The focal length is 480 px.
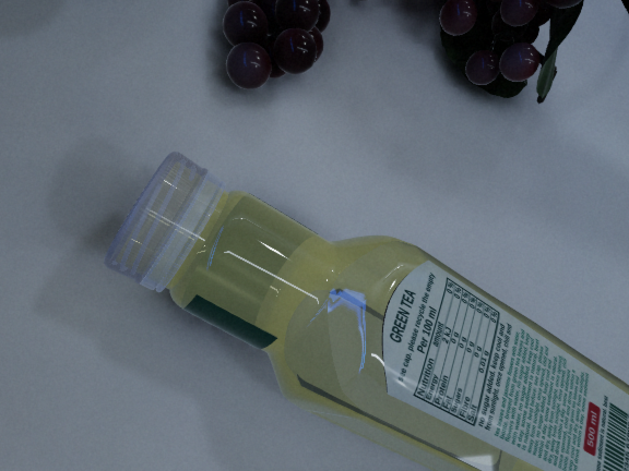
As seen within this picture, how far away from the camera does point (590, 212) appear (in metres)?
0.290

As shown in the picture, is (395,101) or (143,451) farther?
(395,101)

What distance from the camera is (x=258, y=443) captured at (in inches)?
6.65

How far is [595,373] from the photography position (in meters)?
0.170

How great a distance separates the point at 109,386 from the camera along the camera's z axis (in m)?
0.153

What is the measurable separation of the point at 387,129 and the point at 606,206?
16.4 centimetres

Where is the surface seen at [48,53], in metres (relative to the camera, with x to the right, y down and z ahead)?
(-0.094, -0.065, 0.170)

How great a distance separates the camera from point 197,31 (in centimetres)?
19.9

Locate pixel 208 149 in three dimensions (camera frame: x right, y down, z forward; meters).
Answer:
(-0.042, -0.034, 0.188)

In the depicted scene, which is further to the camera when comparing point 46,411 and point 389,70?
point 389,70

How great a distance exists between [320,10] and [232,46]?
0.042m

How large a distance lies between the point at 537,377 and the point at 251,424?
0.321 ft

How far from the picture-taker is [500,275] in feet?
0.796

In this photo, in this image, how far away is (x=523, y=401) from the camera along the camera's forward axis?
0.150 meters

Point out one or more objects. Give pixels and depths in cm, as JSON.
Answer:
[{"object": "yellow bottle", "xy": [329, 315], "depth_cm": 13.7}]

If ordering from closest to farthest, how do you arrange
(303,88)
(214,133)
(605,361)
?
(214,133) < (303,88) < (605,361)

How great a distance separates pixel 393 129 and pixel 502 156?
0.241ft

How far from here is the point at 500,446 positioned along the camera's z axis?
14.3cm
